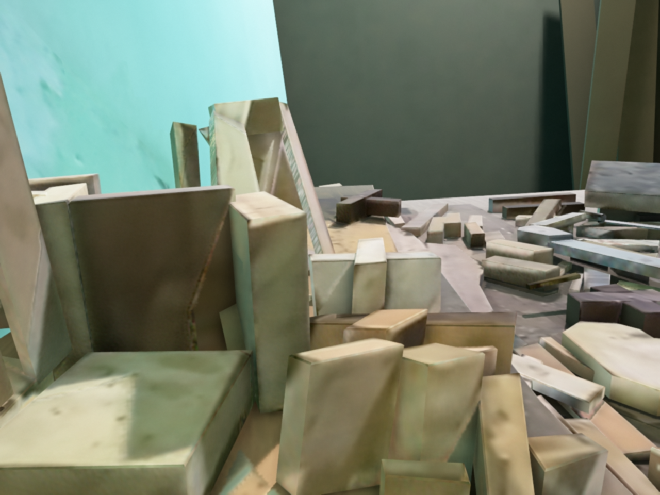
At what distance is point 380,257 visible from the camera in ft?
0.942

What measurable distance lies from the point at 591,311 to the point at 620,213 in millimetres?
408

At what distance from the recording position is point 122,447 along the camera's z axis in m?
0.178

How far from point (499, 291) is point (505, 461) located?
0.331 meters

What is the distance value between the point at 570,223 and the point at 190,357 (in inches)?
21.47

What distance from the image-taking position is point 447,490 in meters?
0.168

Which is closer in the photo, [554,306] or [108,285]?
[108,285]

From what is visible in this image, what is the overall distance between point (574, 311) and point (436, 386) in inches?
9.89

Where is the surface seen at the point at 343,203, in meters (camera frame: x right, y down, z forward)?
(0.017, -0.057, 0.627)

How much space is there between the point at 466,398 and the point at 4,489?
0.567ft

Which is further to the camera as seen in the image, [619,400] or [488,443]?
[619,400]

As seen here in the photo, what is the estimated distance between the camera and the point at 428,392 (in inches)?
7.25

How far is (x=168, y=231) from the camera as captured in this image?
0.262 meters

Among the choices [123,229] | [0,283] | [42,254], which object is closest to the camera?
[0,283]

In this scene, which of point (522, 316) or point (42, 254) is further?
point (522, 316)

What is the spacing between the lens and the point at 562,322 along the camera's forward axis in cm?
40.0

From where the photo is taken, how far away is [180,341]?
280 mm

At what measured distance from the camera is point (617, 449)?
0.231 metres

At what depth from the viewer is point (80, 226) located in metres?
0.244

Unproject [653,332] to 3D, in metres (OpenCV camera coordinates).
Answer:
(0.235, 0.062, 0.352)

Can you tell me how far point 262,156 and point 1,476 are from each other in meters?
0.364

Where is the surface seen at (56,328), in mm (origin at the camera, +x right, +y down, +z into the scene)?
(-136, 40, 241)

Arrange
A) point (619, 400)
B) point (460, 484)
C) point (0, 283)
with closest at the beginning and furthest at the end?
point (460, 484), point (0, 283), point (619, 400)
